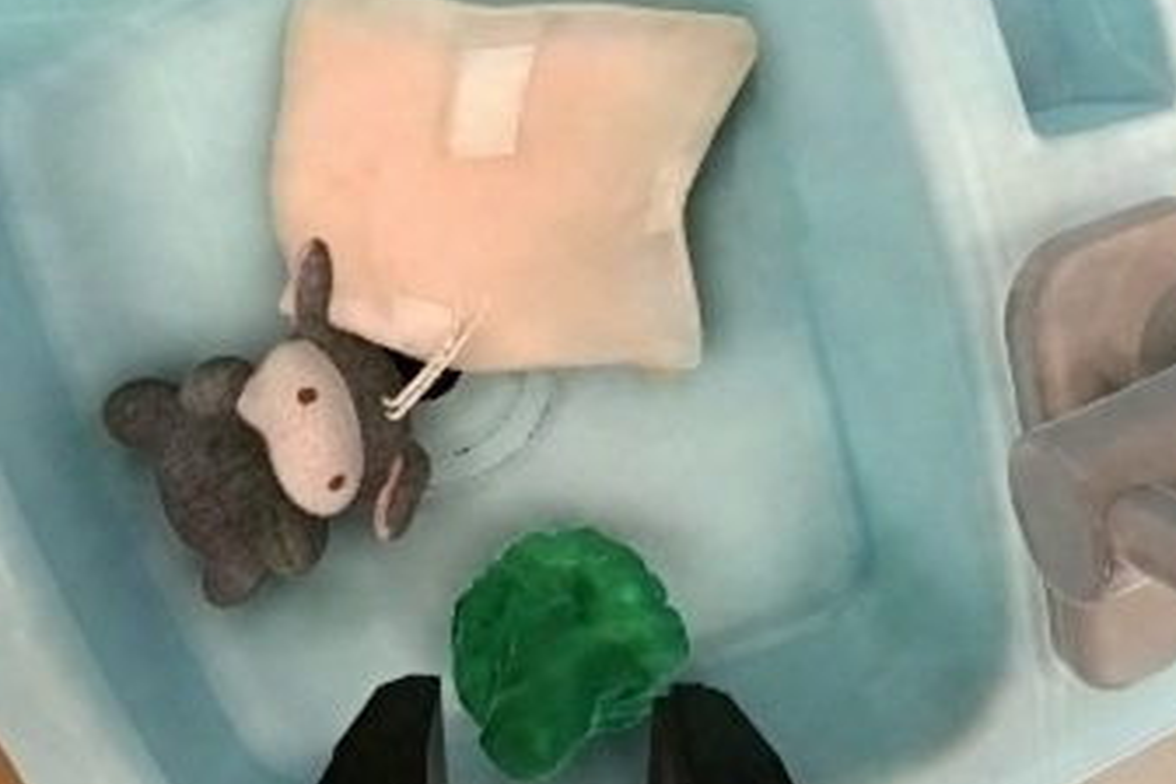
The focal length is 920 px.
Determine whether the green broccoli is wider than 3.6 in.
no
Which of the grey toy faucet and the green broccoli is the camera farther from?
the green broccoli
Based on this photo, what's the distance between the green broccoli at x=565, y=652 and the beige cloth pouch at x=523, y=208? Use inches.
about 3.3 in
